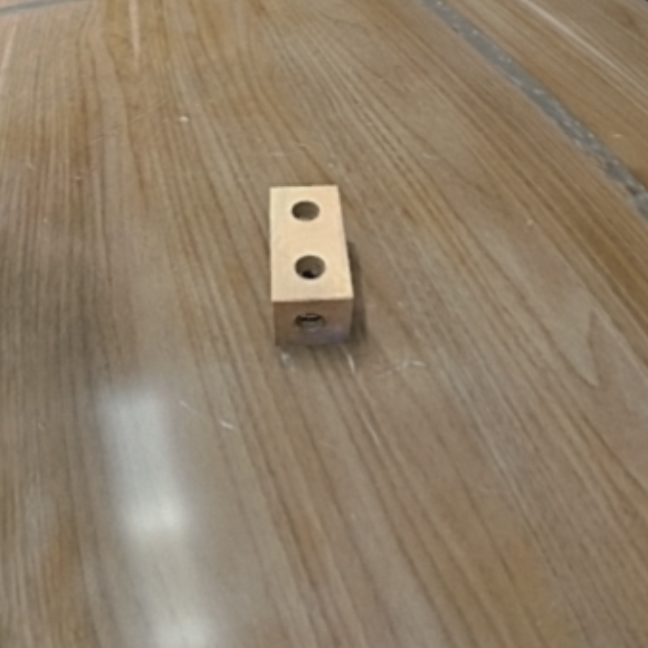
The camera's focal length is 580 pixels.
| the wooden block seen at <304, 295> distance from point <475, 143> | 167 millimetres |
| lens-to-wooden block seen at <304, 295> distance | 206 millimetres |
| larger camera distance point <39, 556> or point <133, 177> | point <133, 177> |
